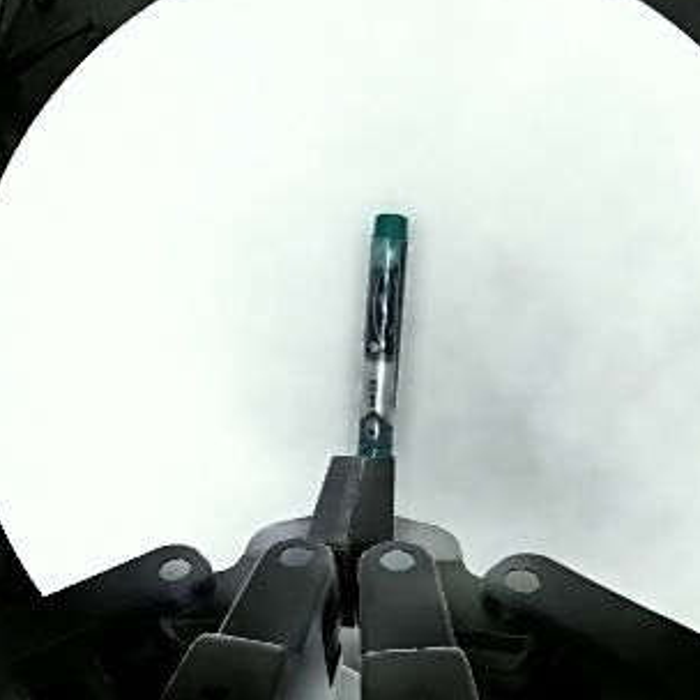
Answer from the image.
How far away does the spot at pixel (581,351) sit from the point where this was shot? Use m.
0.181 m

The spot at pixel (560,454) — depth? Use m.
0.192 m

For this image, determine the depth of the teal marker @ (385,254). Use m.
0.170 m

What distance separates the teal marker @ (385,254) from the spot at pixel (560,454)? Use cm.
12.4 cm

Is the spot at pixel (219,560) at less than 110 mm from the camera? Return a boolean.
false

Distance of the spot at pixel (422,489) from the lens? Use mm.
205 mm

